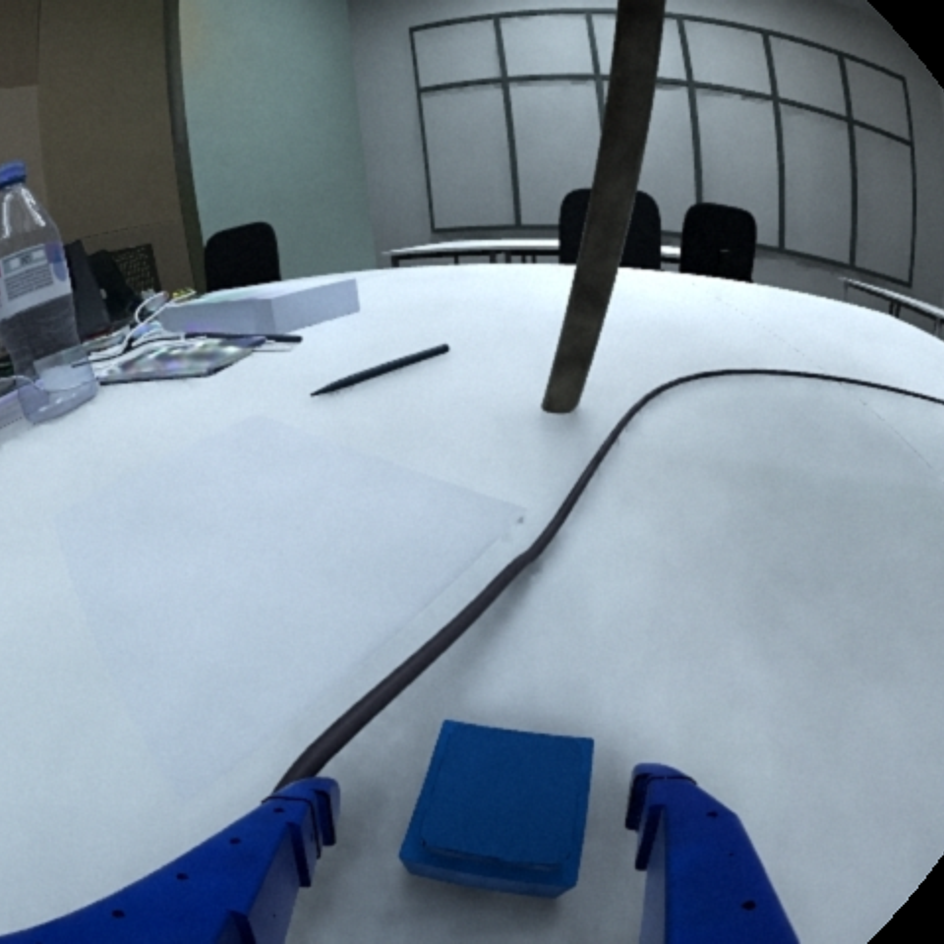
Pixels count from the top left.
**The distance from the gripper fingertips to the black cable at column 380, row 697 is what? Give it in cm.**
1.9 cm

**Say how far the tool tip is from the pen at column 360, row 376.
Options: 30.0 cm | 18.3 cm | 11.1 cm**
30.0 cm

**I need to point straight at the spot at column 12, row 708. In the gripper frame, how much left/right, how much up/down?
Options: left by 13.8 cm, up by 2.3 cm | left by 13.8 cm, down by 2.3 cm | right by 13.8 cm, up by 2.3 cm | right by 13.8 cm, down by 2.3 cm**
left by 13.8 cm, down by 2.3 cm

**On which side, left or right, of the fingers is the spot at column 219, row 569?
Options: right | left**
left

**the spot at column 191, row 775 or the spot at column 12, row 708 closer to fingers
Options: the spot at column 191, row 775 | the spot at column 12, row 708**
the spot at column 191, row 775

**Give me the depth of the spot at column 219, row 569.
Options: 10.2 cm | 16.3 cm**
16.3 cm

